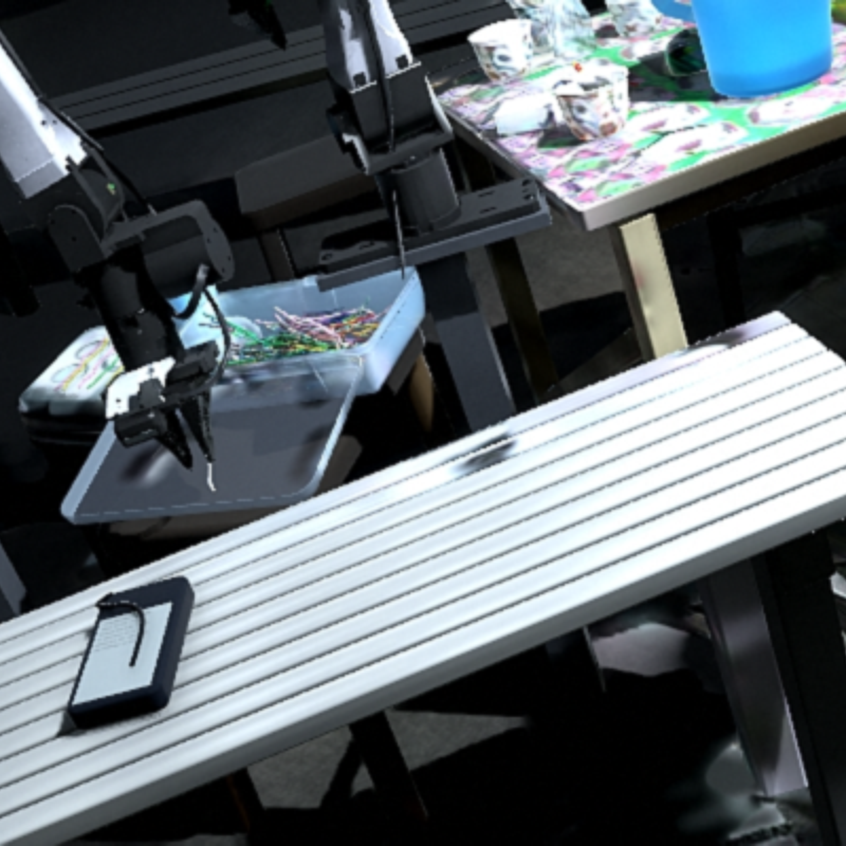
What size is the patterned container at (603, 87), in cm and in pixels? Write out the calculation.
Real span ~ 6.2 cm
Opposite edges: (558, 102), (627, 102)
Apparent span = 627 - 558 = 69 px
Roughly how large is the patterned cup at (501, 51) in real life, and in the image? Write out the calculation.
Real span ~ 5.9 cm
Opposite edges: (478, 59), (530, 41)
Apparent span = sqrt((530 - 478)**2 + (59 - 41)**2) = 55 px
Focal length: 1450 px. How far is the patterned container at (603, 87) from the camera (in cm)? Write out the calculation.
Depth = focal length * real span / apparent span = 1450 * 6.2 / 69 = 130.3 cm
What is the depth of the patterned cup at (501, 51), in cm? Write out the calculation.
Depth = focal length * real span / apparent span = 1450 * 5.9 / 55 = 155.5 cm
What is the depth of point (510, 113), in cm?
139.7
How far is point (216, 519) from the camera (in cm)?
131.6
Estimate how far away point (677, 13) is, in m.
1.354
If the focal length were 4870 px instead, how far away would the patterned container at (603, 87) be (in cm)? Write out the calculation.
Depth = focal length * real span / apparent span = 4870 * 6.2 / 69 = 437.6 cm
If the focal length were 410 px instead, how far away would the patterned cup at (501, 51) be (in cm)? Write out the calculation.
Depth = focal length * real span / apparent span = 410 * 5.9 / 55 = 44.0 cm
